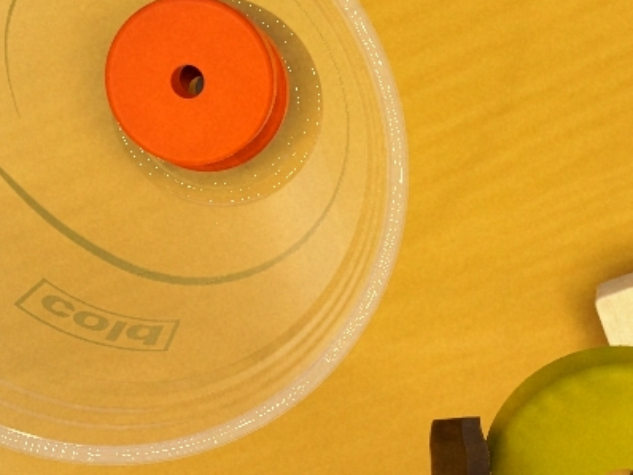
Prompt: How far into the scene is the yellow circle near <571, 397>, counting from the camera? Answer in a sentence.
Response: The photo places the yellow circle near <571, 397> at a depth of 15.0 cm.

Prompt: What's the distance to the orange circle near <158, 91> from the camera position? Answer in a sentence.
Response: The range from the camera to the orange circle near <158, 91> is 25.2 cm.

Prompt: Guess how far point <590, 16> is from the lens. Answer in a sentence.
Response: The range from the camera to point <590, 16> is 26.1 cm.

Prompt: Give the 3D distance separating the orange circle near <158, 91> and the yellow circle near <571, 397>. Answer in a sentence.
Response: The direct distance between the orange circle near <158, 91> and the yellow circle near <571, 397> works out to 13.5 cm.

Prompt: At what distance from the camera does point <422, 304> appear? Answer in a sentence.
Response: The photo places point <422, 304> at a depth of 28.0 cm.

